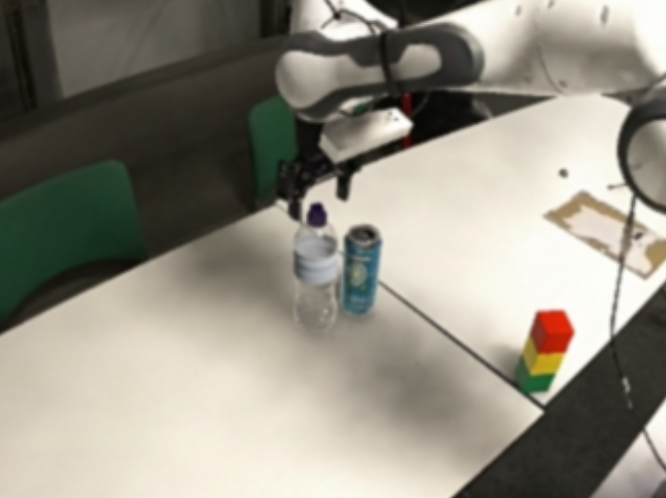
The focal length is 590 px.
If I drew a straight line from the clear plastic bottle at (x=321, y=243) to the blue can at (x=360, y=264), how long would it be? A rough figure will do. 10 centimeters
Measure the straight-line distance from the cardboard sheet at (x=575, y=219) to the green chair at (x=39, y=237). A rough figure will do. 133 centimeters
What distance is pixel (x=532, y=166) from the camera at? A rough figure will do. 155 centimeters
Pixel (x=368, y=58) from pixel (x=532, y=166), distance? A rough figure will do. 112 centimeters
